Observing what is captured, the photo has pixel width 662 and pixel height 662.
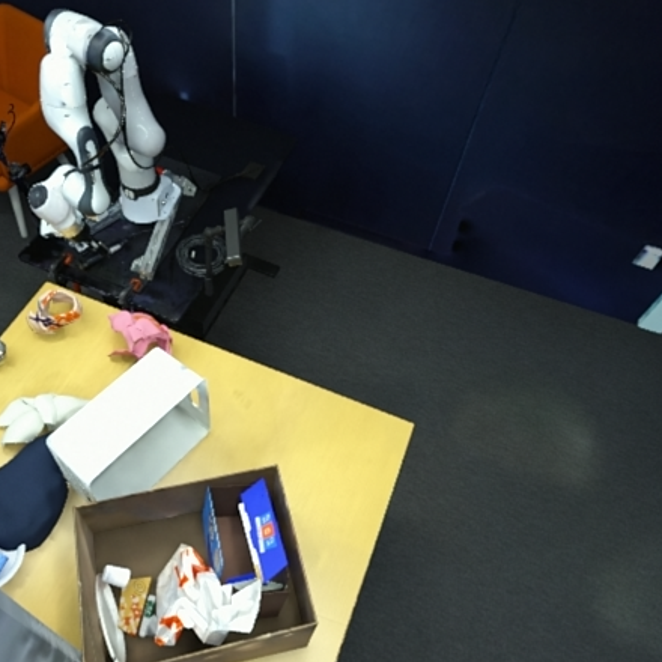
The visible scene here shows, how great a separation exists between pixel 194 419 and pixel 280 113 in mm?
1649

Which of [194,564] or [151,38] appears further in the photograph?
[151,38]

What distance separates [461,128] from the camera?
2.677 metres

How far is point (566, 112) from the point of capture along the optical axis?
249.9 cm

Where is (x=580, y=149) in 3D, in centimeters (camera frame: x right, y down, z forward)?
(97.7, -71.2, 260.0)

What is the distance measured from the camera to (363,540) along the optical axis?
5.464 ft

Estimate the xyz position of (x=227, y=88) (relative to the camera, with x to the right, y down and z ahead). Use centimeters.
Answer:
(-46.5, -108.7, 285.2)

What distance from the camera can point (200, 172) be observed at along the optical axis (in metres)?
2.363

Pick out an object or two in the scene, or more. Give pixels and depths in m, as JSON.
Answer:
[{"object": "white crumpled cloth", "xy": [23, 425], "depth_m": 1.641}, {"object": "plastic bag", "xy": [208, 605], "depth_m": 1.333}]

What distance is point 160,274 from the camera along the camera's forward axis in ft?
6.831

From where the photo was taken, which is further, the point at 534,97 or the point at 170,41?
the point at 170,41

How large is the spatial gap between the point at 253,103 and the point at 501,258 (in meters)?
1.381

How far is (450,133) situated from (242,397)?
1525 mm

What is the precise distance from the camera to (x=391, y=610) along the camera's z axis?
2.275 metres

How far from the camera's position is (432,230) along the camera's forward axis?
3.141 metres

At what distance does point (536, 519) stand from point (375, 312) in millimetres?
1150

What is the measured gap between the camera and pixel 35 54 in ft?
9.349

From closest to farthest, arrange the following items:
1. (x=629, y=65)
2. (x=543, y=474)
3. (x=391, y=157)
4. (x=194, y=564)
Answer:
(x=194, y=564) < (x=629, y=65) < (x=543, y=474) < (x=391, y=157)
